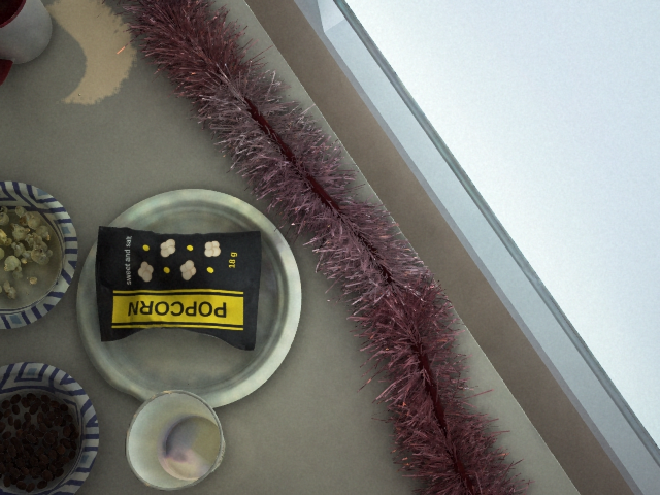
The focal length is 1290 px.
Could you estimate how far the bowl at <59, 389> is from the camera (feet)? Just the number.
4.1
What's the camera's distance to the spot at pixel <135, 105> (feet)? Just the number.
4.4
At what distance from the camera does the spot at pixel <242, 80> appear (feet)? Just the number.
4.3
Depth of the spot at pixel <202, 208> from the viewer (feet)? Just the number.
4.2
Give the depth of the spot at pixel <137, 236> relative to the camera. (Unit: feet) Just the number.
4.1
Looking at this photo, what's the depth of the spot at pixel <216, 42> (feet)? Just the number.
4.3
